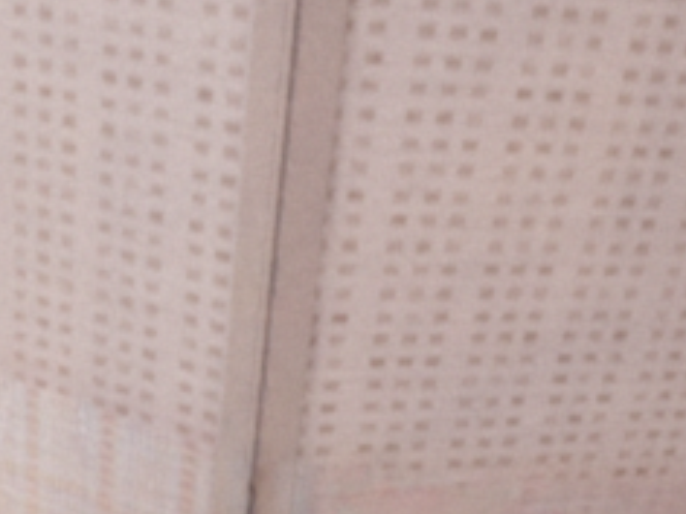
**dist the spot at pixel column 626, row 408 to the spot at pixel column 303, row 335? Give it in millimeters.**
~279 mm

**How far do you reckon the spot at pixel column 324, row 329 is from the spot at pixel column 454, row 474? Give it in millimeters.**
~169 mm

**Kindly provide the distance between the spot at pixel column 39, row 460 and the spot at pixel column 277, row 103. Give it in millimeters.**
~359 mm

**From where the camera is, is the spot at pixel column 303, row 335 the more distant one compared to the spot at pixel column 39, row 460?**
No

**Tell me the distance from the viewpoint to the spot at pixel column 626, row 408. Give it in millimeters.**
~794 mm

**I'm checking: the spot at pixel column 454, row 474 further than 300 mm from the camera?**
Yes

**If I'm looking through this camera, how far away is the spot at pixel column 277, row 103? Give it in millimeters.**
~624 mm

